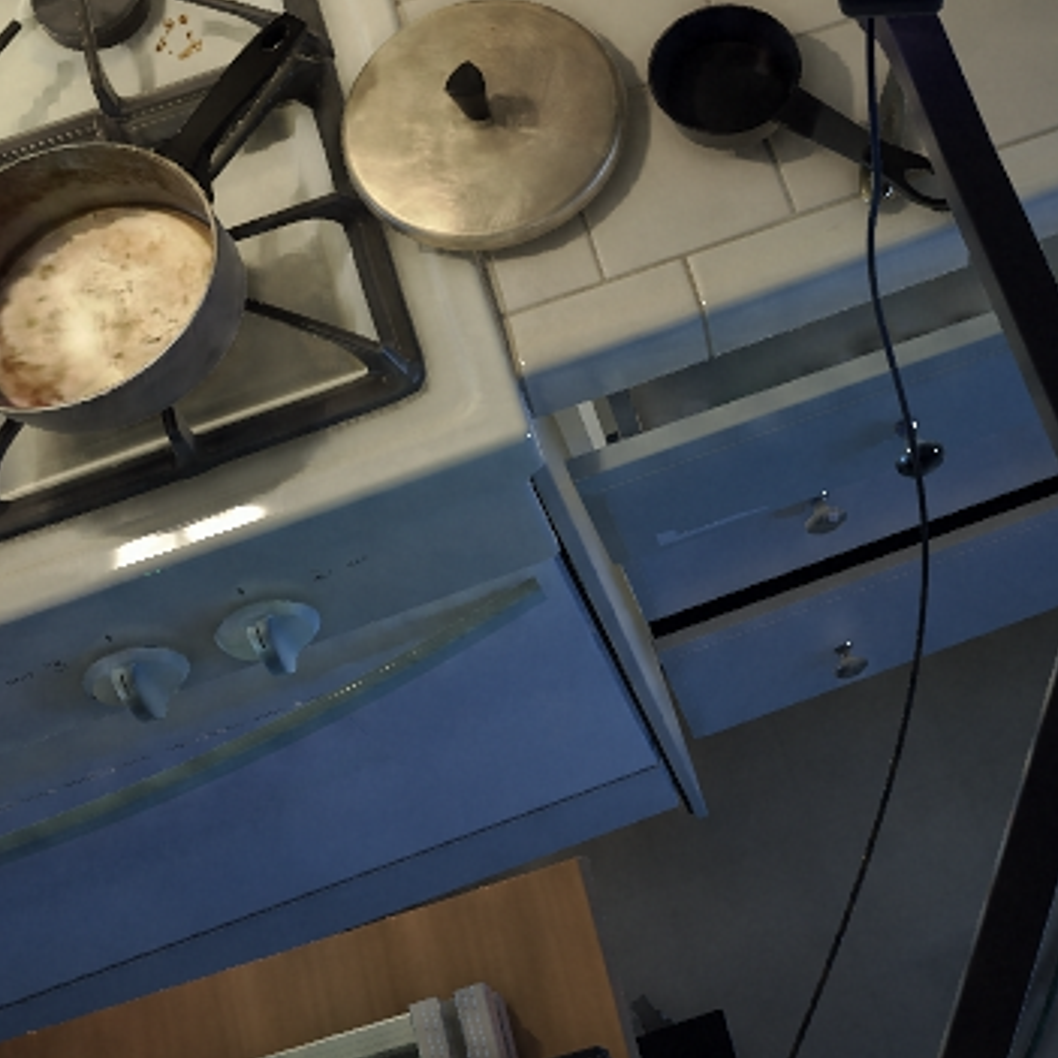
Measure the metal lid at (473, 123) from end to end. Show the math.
True size ≈ 16.0 cm
Edges: (344, 123), (626, 123)
Size in the image = 626 - 344 = 282 px
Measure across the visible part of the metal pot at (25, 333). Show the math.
True size ≈ 14.3 cm
Edges: (83, 142), (209, 373)
Size in the image = √((209 - 83)² + (373 - 142)²) = 263 px
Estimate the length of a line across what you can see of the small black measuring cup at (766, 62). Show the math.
True size ≈ 7.5 cm
Edges: (755, 144), (772, 18)
Size in the image = √((772 - 755)² + (144 - 18)²) = 127 px
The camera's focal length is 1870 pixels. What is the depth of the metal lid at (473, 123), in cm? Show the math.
Distance from the camera = focal length · true size / size in the image = 1870 · 16.0 / 282 = 106.1 cm
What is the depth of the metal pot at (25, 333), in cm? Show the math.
Distance from the camera = focal length · true size / size in the image = 1870 · 14.3 / 263 = 101.7 cm
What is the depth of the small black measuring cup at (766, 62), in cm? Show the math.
Distance from the camera = focal length · true size / size in the image = 1870 · 7.5 / 127 = 110.4 cm
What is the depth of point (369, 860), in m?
1.497
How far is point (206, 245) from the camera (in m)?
1.022
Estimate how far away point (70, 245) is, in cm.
102.9
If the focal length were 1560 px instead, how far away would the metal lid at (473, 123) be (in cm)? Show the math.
Distance from the camera = focal length · true size / size in the image = 1560 · 16.0 / 282 = 88.5 cm
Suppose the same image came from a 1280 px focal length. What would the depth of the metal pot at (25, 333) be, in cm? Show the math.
Distance from the camera = focal length · true size / size in the image = 1280 · 14.3 / 263 = 69.6 cm
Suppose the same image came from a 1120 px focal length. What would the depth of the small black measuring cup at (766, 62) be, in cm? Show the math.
Distance from the camera = focal length · true size / size in the image = 1120 · 7.5 / 127 = 66.1 cm
